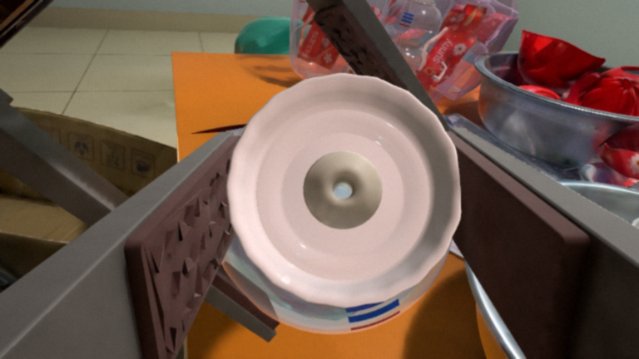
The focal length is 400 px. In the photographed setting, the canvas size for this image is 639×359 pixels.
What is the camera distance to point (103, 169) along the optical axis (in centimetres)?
69.9

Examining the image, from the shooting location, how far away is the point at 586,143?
1.408ft

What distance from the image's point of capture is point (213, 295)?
0.354ft

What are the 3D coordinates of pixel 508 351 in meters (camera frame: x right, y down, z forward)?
(0.081, 0.074, 0.169)

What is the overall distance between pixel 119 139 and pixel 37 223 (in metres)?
0.23

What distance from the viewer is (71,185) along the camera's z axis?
91 mm

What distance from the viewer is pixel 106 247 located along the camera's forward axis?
4.2 cm

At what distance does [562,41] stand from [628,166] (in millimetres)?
199

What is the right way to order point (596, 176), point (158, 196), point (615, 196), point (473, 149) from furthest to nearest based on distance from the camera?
point (596, 176), point (615, 196), point (473, 149), point (158, 196)

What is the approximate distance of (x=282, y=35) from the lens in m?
1.06

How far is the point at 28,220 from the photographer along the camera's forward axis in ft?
2.37

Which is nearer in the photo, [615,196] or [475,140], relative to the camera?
[475,140]

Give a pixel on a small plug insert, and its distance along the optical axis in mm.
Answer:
[359,180], 84 mm

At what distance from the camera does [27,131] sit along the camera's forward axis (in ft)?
0.31

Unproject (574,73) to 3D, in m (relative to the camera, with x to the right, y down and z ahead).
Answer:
(0.333, -0.139, 0.516)

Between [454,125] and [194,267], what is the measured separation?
1.649 feet

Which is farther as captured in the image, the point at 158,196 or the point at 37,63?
the point at 37,63

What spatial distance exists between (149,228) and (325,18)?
0.09 m
